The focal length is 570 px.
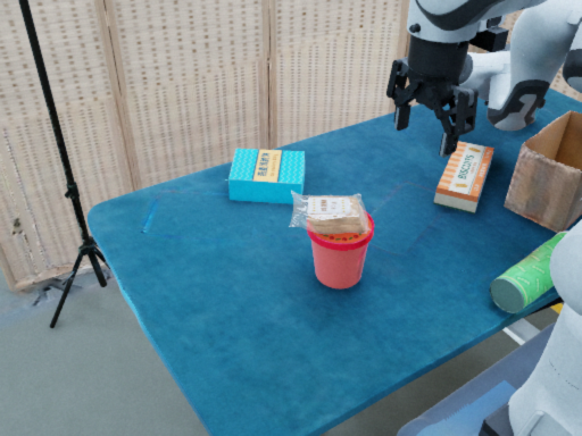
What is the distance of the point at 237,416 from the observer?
2.660 feet

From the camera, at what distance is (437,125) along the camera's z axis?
151.3cm

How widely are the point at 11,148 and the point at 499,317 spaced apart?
1.47 metres

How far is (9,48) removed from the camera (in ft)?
5.18

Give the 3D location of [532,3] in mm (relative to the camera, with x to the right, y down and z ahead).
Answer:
(258, -229, 612)

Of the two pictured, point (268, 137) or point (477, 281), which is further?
point (268, 137)

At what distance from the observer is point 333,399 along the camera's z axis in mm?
835

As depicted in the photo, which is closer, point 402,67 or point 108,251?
point 402,67

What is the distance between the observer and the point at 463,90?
0.73 m

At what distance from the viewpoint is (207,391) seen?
33.21 inches

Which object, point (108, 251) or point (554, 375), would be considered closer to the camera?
point (554, 375)

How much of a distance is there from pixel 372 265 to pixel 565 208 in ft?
1.31

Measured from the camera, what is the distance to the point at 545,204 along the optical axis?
1142mm

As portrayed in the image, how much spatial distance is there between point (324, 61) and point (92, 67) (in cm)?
77.7

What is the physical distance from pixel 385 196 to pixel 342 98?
95.8cm

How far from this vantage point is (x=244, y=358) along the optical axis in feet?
2.93

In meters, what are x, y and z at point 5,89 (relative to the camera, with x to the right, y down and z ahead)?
(-0.816, -0.368, 1.632)
